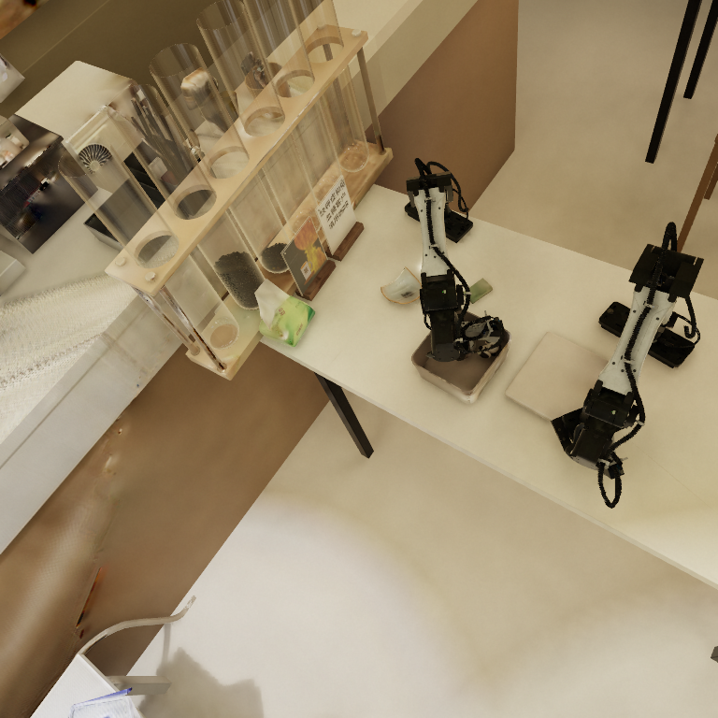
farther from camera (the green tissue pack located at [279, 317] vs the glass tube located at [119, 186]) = the green tissue pack
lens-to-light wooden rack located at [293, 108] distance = 1.39m
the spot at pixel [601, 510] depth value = 1.20m
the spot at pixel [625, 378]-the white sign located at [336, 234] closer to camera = the spot at pixel [625, 378]
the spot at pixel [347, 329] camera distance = 1.54m
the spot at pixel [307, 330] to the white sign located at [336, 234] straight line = 0.28m
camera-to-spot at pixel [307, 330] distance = 1.57m
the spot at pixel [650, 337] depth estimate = 0.96m
